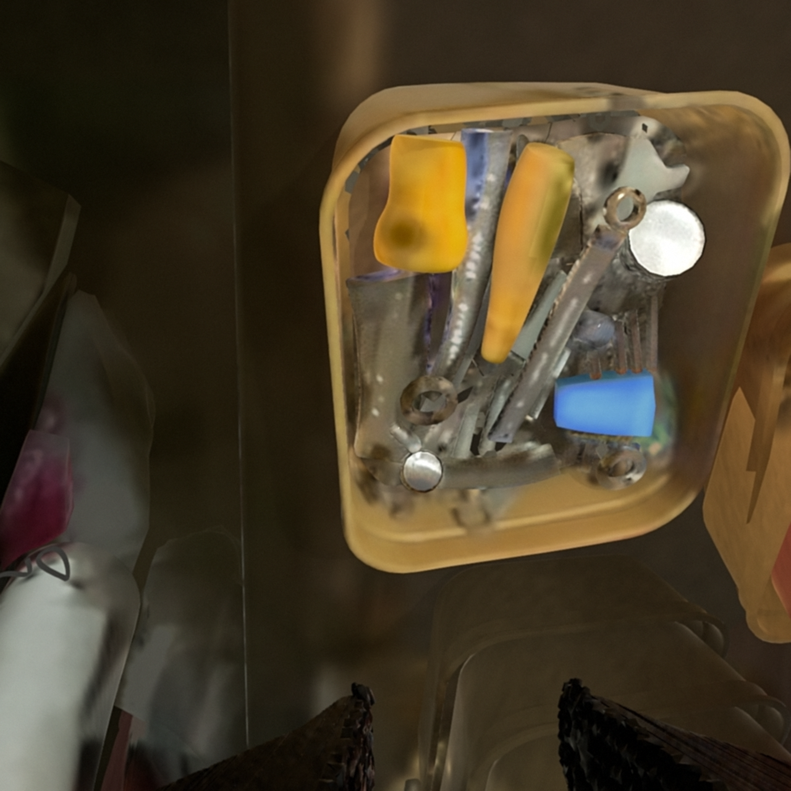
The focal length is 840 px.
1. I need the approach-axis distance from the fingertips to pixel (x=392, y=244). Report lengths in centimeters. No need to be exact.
14 centimeters ahead.
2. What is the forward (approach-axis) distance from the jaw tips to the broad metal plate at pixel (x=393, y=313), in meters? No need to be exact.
Around 0.16 meters to go.
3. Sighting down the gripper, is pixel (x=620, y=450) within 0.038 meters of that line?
No
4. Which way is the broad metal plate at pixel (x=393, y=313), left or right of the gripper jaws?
I'd say left.
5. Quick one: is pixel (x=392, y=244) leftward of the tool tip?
Yes
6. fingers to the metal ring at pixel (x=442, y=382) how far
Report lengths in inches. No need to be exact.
Around 7 inches to the metal ring at pixel (x=442, y=382).
